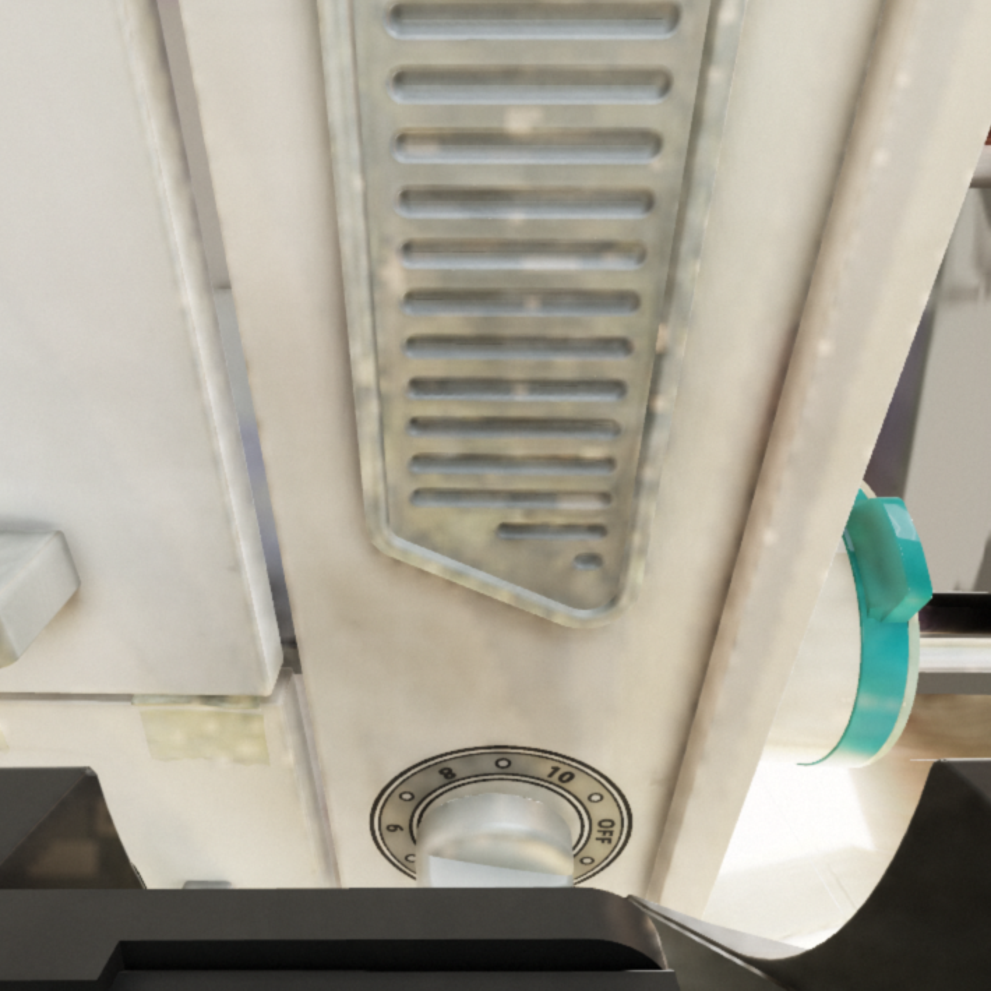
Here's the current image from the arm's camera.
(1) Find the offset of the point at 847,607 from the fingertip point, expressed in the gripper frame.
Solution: Right: 11.7 centimeters, up: 3.4 centimeters, forward: 7.7 centimeters.
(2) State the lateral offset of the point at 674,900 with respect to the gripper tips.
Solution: Right: 4.3 centimeters.
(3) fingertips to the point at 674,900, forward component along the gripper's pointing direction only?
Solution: Approximately 1.1 centimeters.
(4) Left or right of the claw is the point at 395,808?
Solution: Left.
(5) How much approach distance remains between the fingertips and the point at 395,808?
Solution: Approximately 0.8 centimeters.
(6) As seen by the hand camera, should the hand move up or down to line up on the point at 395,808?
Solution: Up.
